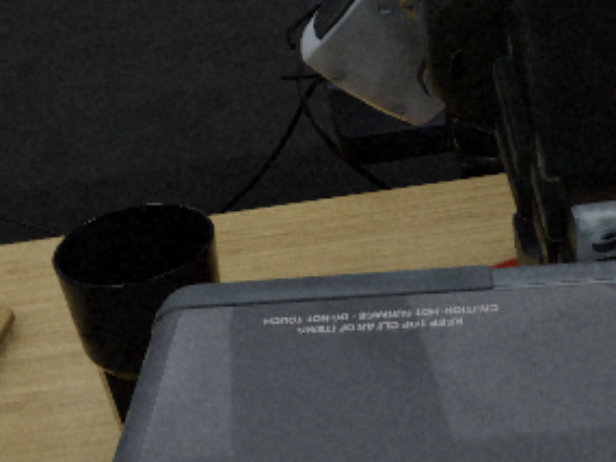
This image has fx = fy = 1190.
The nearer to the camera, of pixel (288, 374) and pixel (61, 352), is pixel (288, 374).
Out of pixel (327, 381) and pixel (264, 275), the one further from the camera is pixel (264, 275).
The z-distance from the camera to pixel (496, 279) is 0.268 m.
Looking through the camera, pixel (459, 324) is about 0.255 m away.
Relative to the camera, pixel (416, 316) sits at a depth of 0.259 m.
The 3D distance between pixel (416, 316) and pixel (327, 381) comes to 0.028 m.
